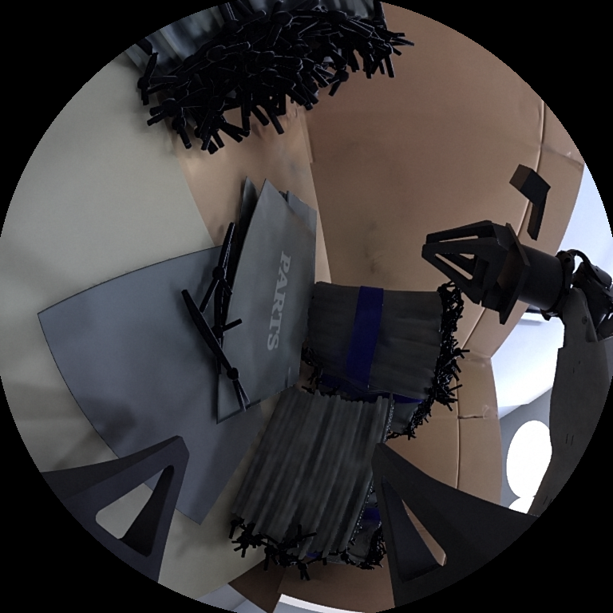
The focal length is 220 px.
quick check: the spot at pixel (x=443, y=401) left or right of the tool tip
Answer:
right
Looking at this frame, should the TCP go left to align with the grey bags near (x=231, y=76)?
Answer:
Yes
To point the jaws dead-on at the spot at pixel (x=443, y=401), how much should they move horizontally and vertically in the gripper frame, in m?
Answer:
right: 0.167 / down: 0.064
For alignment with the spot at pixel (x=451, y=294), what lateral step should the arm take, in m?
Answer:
right: 0.191
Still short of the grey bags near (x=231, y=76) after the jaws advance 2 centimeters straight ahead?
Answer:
No
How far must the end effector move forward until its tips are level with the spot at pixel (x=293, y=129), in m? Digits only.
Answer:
0.214
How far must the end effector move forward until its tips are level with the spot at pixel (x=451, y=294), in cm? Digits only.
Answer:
15.9
